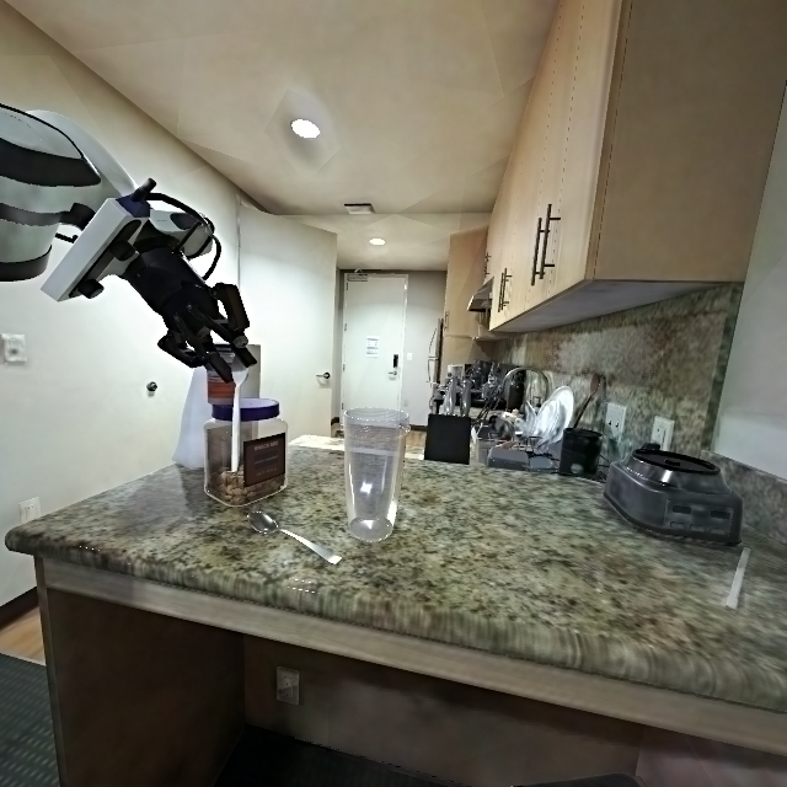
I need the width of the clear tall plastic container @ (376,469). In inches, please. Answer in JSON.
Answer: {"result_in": 3.4}
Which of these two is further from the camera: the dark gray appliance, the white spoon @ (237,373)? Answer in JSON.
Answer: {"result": "dark gray appliance"}
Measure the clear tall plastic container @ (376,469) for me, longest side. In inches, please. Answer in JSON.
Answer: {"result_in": 8.1}
